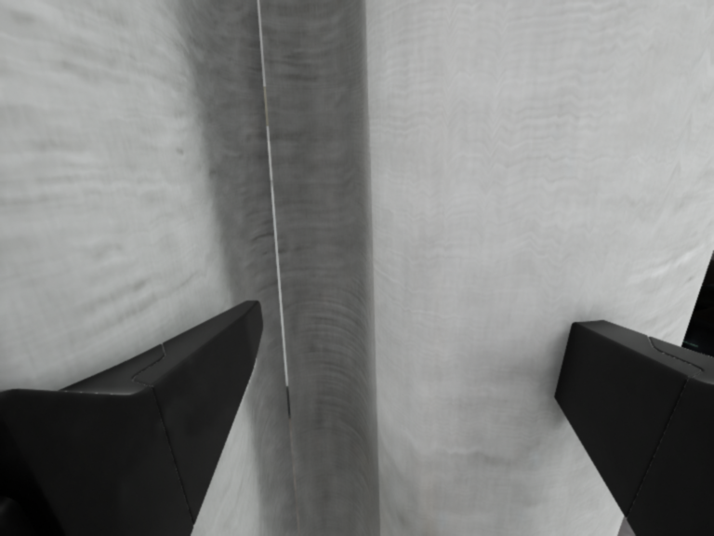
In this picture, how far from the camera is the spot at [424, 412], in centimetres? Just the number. 10.6
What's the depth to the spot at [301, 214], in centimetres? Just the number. 16.3
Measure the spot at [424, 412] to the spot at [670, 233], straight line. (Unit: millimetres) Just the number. 80
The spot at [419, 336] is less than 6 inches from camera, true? yes
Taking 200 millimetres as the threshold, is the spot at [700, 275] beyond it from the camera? no
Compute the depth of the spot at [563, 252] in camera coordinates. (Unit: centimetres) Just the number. 7.9
